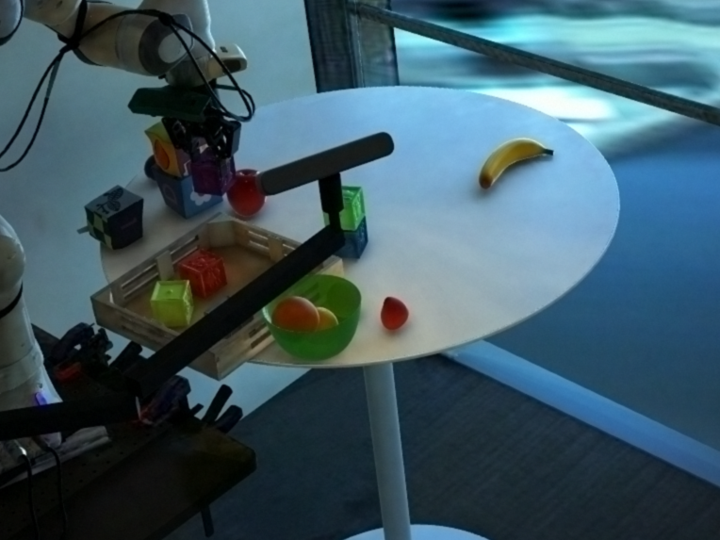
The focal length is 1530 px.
- Tell me: the spot at (x=152, y=520) or the purple block at (x=210, y=183), which is nearer the camera?
- Pretty sure it's the spot at (x=152, y=520).
- Tell me: the orange at (x=306, y=315) or the yellow banana at (x=521, y=151), which is nearer the camera?
- Pretty sure it's the orange.
- How far off is the light green block at (x=169, y=303) from whoever took this picture?
- Somewhere near 2.44 m.
- the depth at the red block at (x=203, y=267)?
- 2.50 m or so.
- Estimate how far from the lens the spot at (x=200, y=228) is.
- The spot at (x=200, y=228) sits about 2.61 m away.
